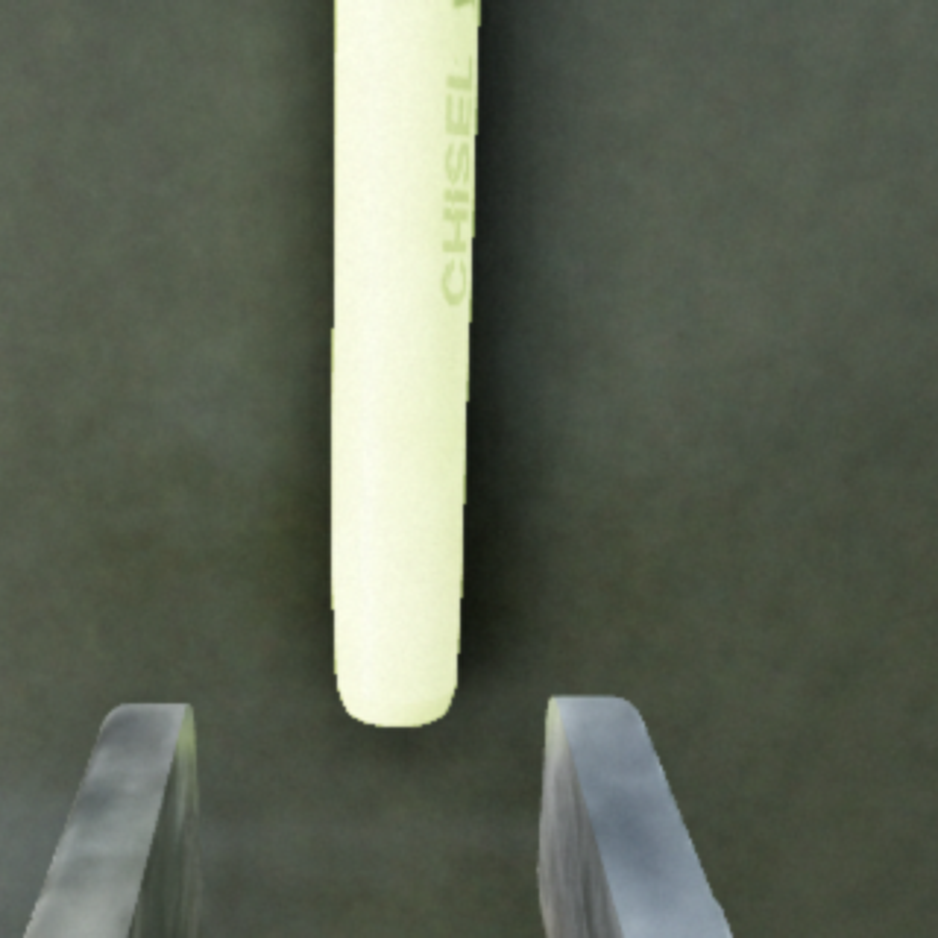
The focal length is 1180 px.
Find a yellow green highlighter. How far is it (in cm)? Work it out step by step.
Location: (400, 461)
Endpoints: (334, 361), (468, 364)
Span in the image = sqrt((468 - 334)^2 + (364 - 361)^2) = 134 px
True span: about 1.3 cm
Depth = focal length * true span / span in the image = 1180 * 1.3 / 134 = 11.4 cm
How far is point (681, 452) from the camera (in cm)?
12.9
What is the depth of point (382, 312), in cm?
11.4
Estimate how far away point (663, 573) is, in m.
0.131
